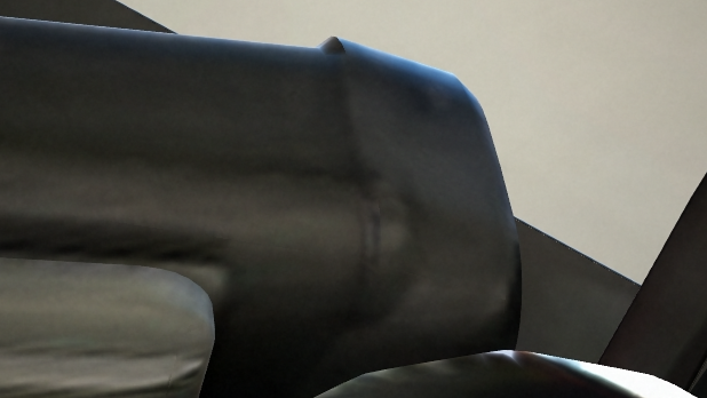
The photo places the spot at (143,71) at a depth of 21.6in.
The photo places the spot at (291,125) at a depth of 21.6in.
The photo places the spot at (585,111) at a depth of 63.2in.
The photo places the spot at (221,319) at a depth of 21.6in.
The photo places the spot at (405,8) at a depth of 63.9in.
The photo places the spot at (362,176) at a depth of 21.4in.
